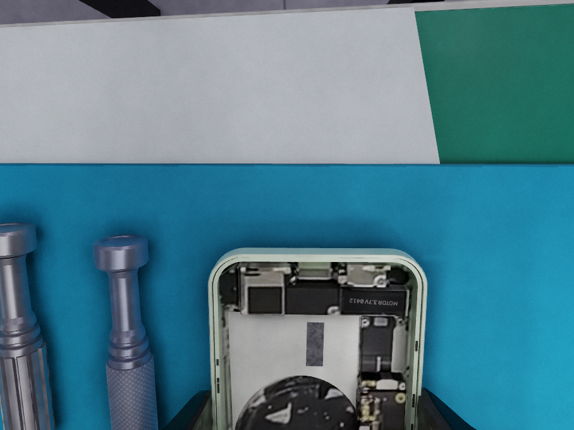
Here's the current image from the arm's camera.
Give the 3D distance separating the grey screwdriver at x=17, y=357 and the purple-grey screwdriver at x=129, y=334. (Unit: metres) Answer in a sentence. The purple-grey screwdriver at x=129, y=334 lies at a distance from the grey screwdriver at x=17, y=357 of about 0.039 metres.
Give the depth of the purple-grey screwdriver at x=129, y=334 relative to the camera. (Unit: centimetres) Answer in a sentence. The depth of the purple-grey screwdriver at x=129, y=334 is 15.4 centimetres.
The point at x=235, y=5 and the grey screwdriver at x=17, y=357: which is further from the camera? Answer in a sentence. Measured from the camera, the farther of the point at x=235, y=5 and the grey screwdriver at x=17, y=357 is the point at x=235, y=5.
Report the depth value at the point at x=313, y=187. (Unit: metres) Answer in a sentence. The distance between the lens and the point at x=313, y=187 is 0.155 metres.
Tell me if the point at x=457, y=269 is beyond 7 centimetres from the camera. Yes
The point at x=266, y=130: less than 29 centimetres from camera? Yes
